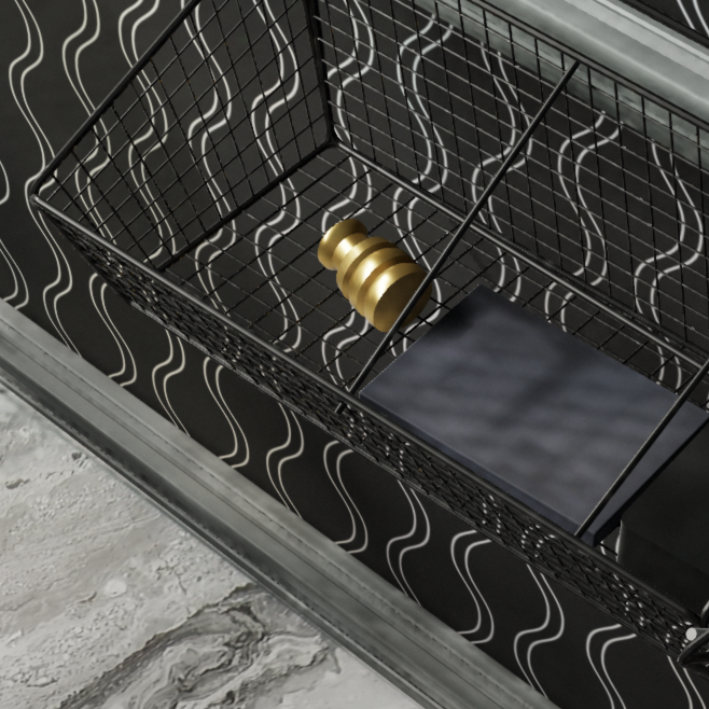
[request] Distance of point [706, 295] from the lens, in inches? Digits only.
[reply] 41.4
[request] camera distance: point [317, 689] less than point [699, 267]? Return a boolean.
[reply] False
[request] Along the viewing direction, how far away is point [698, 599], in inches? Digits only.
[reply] 36.6
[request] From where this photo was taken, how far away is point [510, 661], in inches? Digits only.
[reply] 51.8
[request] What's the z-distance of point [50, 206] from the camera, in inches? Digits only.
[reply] 38.2
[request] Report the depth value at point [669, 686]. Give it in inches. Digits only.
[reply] 48.3
